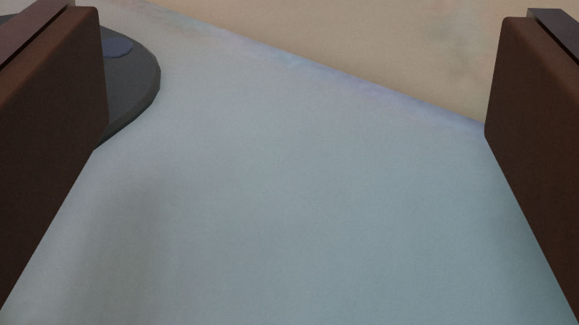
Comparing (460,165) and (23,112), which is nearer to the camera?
(23,112)

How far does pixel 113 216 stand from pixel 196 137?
20 millimetres

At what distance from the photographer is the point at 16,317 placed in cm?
8.3

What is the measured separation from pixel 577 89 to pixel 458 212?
0.038 meters

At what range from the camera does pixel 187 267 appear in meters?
0.090

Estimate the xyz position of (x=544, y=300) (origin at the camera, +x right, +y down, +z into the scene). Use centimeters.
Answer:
(3.1, 1.7, 8.7)

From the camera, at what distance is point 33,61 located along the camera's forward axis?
0.065 metres

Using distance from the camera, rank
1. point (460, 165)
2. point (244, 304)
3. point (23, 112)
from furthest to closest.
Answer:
1. point (460, 165)
2. point (244, 304)
3. point (23, 112)

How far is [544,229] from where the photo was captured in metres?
0.066

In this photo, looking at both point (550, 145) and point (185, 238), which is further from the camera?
point (185, 238)

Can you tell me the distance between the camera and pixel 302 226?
95mm

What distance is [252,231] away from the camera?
9.5cm

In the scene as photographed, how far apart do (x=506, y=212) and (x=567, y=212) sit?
38 mm

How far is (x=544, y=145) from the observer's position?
6.7cm

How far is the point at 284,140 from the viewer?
0.109 m

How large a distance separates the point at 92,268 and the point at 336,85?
0.052 meters

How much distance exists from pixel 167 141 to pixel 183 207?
0.59 inches

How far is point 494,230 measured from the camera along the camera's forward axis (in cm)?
9.6

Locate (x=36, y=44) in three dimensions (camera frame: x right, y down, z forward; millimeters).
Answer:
(-25, -12, 70)

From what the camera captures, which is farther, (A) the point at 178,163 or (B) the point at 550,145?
(A) the point at 178,163

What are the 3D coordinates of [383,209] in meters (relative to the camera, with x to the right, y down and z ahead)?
(0.013, 0.006, 0.098)

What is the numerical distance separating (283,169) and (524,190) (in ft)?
0.132

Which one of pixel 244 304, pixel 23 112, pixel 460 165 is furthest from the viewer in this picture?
pixel 460 165
